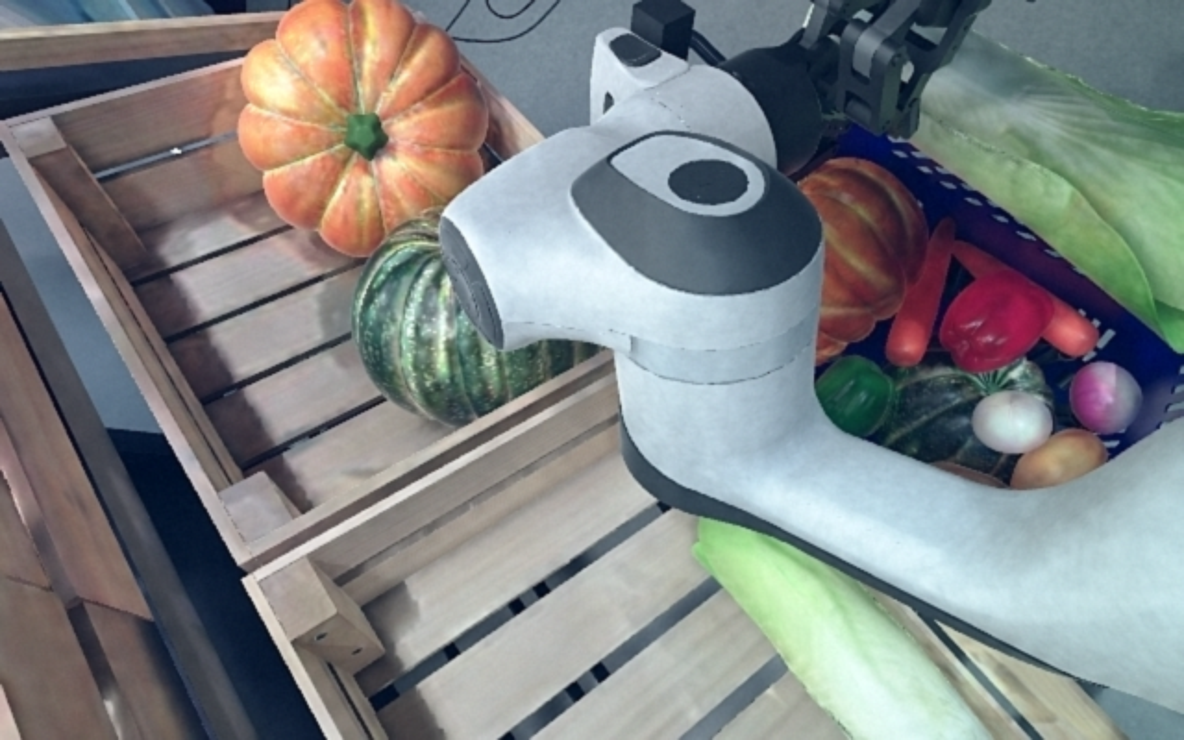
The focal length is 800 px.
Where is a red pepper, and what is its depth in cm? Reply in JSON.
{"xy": [968, 332], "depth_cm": 73.1}
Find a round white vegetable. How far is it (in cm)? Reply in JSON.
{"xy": [1023, 419], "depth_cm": 70.7}
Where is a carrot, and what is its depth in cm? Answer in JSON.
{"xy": [1072, 337], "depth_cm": 73.2}
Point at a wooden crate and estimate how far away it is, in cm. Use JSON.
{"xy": [585, 505], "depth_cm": 65.7}
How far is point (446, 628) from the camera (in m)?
0.58
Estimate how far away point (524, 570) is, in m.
0.62
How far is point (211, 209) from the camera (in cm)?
77.3
